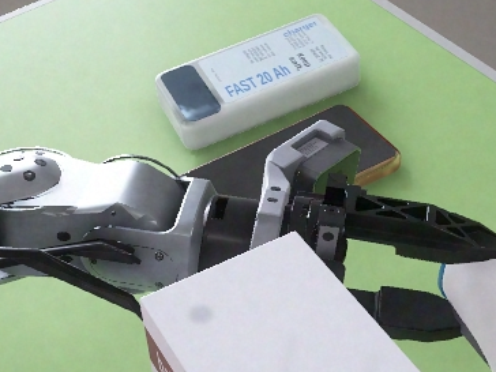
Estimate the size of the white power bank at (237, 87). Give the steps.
Actual size ≈ 14.9 cm
Endpoints: (167, 115), (351, 44)
Size in pixels = √((351 - 167)² + (115 - 44)²) = 197 px
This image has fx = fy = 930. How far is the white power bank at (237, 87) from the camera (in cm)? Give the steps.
Depth = focal length · actual size / size in pixels = 930 · 14.9 / 197 = 70.3 cm
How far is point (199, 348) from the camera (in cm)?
33.1
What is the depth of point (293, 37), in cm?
70.6
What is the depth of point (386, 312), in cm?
45.5
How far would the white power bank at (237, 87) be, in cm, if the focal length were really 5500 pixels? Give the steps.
Depth = focal length · actual size / size in pixels = 5500 · 14.9 / 197 = 416.0 cm
